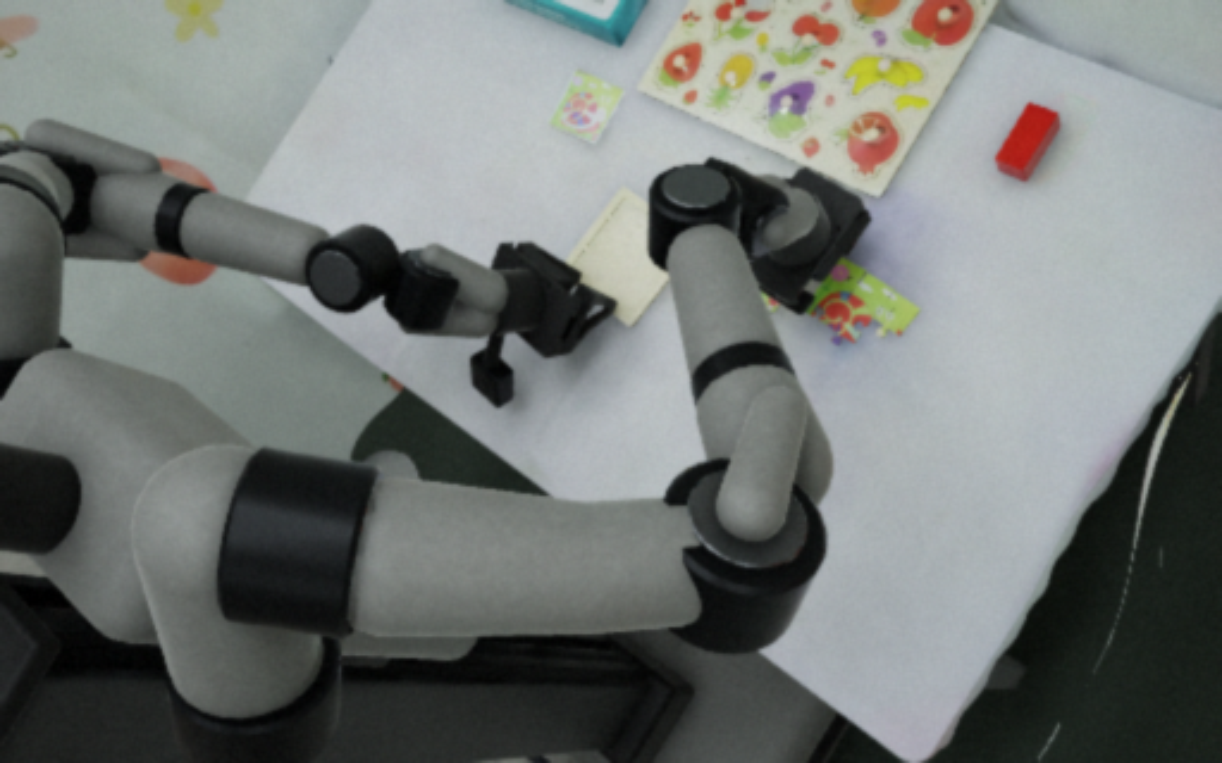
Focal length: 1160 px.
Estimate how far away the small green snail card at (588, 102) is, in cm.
119.6
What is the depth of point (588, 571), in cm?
56.5
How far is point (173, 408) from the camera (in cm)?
73.8
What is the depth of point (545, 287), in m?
1.032
